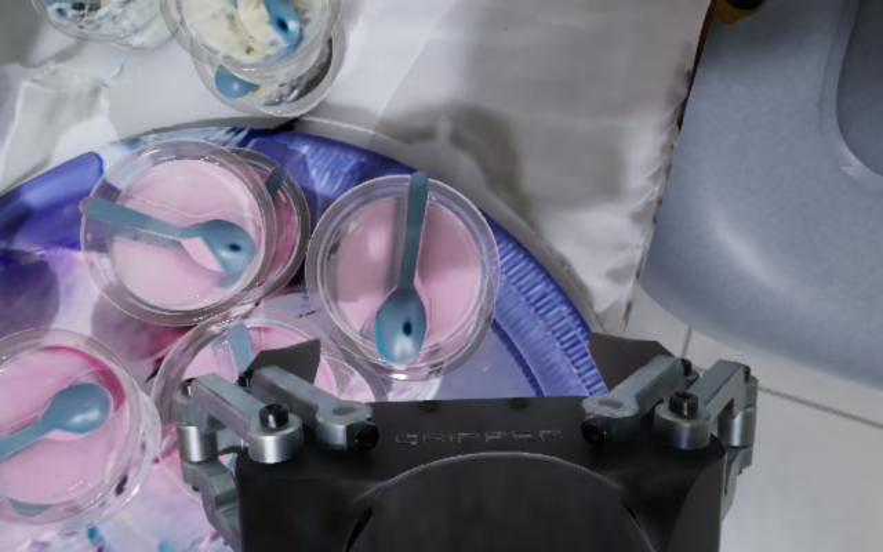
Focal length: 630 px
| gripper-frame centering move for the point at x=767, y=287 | 12 inches right / 2 inches down |
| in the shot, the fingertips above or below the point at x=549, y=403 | above |
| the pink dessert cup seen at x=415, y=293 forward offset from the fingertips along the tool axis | 1 inch |
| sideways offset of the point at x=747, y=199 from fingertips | 11 inches right |
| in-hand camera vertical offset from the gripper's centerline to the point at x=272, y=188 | 2 inches up |
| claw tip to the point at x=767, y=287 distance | 17 inches |
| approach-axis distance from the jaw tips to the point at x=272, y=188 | 4 inches |
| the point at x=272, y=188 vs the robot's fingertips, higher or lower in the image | higher |
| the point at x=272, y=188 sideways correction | 3 inches left |
